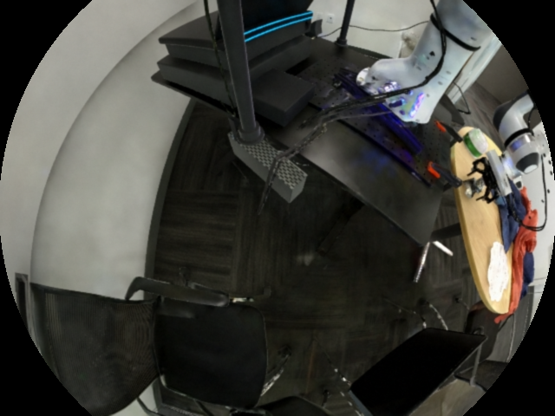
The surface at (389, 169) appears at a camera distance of 37.0 cm.
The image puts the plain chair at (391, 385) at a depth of 33.4 cm.
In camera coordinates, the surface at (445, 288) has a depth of 98.5 cm.
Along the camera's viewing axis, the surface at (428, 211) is 34.1 cm out.
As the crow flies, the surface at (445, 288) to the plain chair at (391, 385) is 114.6 cm.
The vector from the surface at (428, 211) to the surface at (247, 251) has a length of 93.9 cm.
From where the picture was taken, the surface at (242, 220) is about 114.2 cm away.
